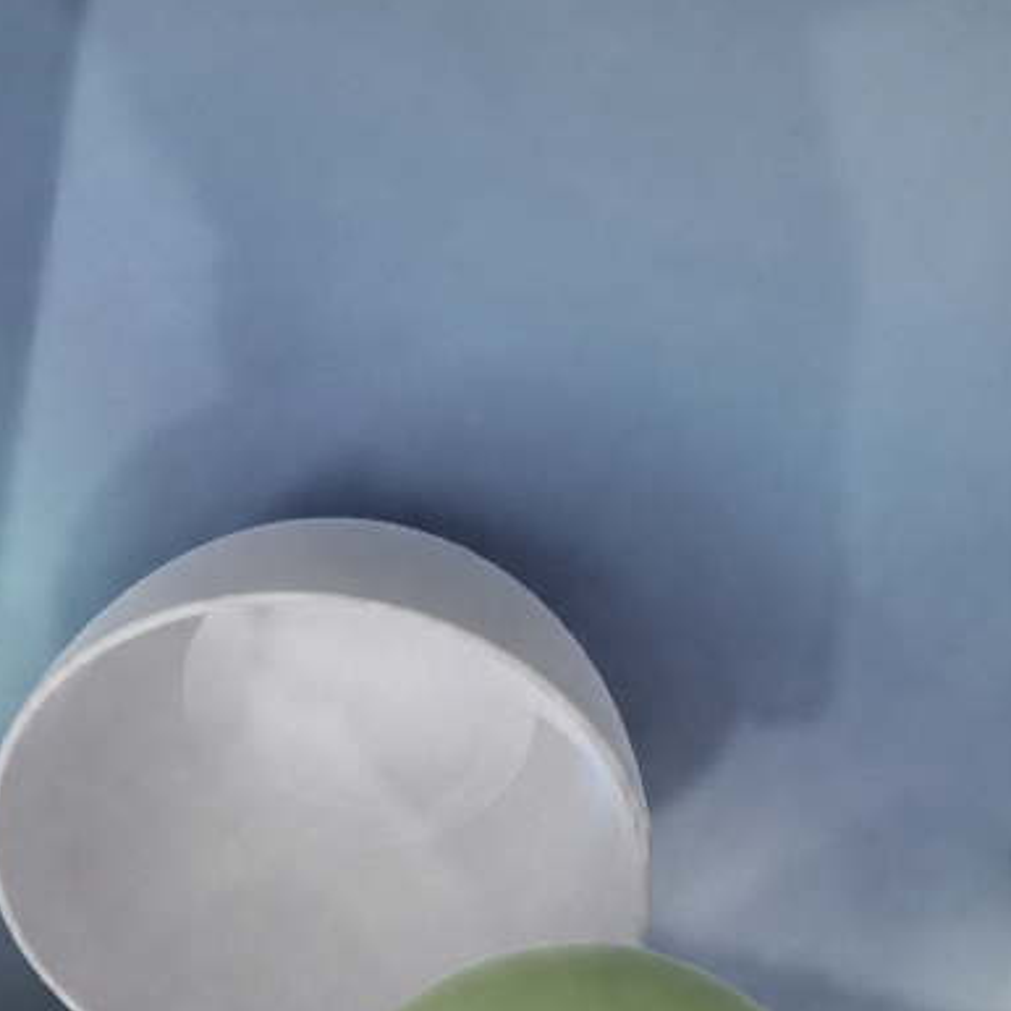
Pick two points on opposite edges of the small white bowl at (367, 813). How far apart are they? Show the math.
Real size ≈ 10.5 cm
Edges: (21, 949), (589, 660)
Size in pixels = √((589 − 21)² + (949 − 660)²) = 637 px
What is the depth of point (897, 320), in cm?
24.4
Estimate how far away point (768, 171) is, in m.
0.23
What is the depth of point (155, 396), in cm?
25.5
